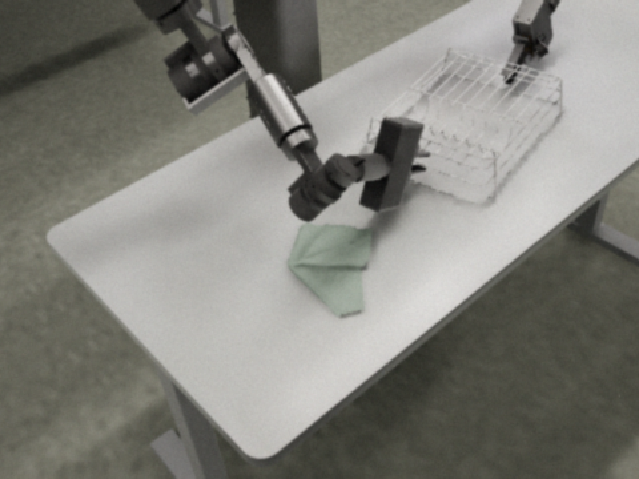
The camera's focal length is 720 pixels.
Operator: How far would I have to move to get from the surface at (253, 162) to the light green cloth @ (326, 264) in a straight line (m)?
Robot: 0.36 meters.
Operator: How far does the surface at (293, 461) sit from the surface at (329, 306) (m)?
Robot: 0.79 meters.
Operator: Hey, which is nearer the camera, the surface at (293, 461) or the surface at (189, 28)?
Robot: The surface at (189, 28).
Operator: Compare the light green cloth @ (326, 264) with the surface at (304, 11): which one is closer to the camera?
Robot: The light green cloth @ (326, 264).
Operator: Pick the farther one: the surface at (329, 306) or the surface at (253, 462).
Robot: The surface at (329, 306).
